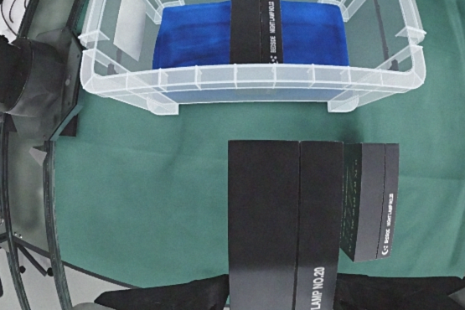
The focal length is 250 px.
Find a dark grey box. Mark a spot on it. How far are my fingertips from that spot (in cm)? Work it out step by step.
Where the fingertips would meet: at (276, 276), depth ≈ 12.2 cm
Dark grey box: at (262, 163), depth ≈ 10.2 cm
Forward = object depth − fingertip depth = 10.2 − 12.2 = -2.0 cm
Right of the fingertips ≈ -0.9 cm
Down from the fingertips ≈ -6.4 cm
Straight-line distance = √(forward² + right² + down²) = √((-2.0)² + (-0.9)² + (-6.4)²) = 6.8 cm
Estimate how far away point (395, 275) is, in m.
0.339
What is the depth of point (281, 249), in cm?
10.2
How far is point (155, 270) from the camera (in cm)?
33.7
